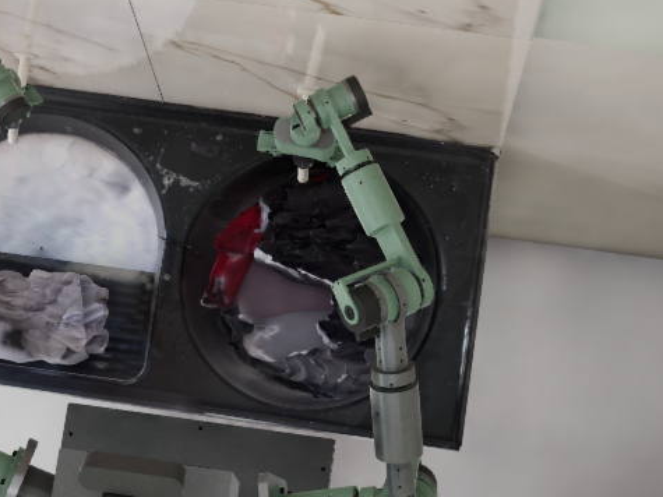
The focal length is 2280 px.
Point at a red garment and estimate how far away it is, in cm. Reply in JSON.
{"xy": [231, 267], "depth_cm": 412.8}
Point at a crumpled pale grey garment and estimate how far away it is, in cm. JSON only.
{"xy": [49, 300], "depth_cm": 404.2}
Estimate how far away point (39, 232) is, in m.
4.176
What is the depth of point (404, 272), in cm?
337.7
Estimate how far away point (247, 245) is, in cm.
413.7
